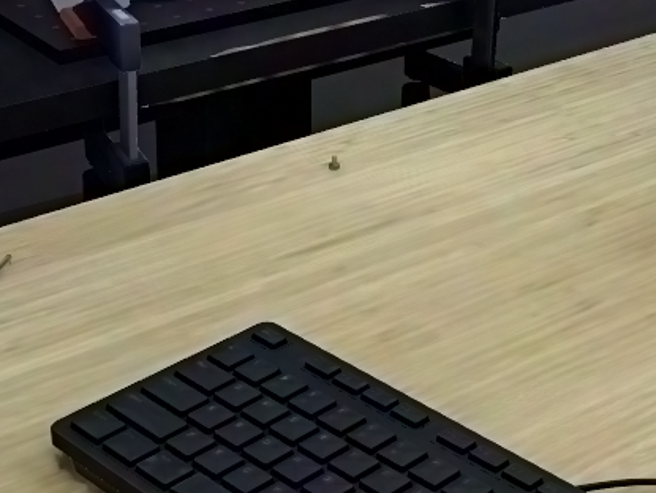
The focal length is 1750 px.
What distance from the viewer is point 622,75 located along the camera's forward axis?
1.20 m

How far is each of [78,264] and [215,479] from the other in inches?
9.92

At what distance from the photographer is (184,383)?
0.80 meters

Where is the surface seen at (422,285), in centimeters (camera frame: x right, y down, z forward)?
(5.0, 2.0, 92.4)

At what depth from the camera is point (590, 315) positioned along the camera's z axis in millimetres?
890

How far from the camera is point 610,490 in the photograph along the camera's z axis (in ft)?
2.46

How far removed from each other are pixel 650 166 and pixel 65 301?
366mm

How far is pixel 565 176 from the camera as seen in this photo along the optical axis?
1.04 m

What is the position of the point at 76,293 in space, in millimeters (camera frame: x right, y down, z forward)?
(-130, 24, 926)

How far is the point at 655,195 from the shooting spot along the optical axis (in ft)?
3.34

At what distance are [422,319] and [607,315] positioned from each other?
9.5 centimetres

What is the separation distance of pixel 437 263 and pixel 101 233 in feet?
0.62

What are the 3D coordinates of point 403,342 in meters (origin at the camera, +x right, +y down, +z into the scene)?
(0.038, 0.047, 0.870)

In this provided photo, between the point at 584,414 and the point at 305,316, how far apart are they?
0.16 metres

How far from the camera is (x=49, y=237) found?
98.5cm

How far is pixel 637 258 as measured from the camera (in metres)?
0.95

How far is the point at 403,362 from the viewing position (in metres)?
0.85
